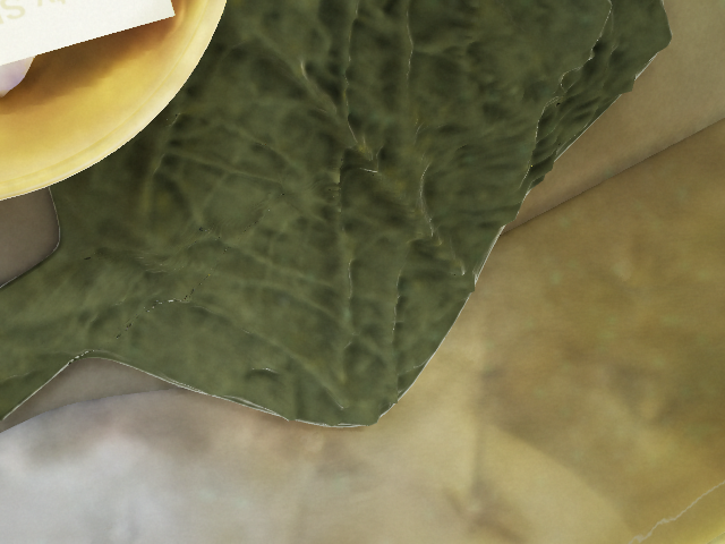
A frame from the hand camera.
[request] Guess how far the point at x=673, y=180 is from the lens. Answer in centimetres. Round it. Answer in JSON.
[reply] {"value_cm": 76}
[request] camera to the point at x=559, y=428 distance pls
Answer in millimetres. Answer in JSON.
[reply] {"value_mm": 595}
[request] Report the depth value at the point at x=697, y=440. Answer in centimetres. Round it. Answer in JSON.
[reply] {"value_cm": 57}
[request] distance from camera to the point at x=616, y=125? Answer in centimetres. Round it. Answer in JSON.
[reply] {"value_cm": 73}
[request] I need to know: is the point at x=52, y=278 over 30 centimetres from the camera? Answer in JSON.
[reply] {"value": true}
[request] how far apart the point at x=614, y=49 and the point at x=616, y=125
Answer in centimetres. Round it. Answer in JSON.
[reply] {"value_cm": 11}
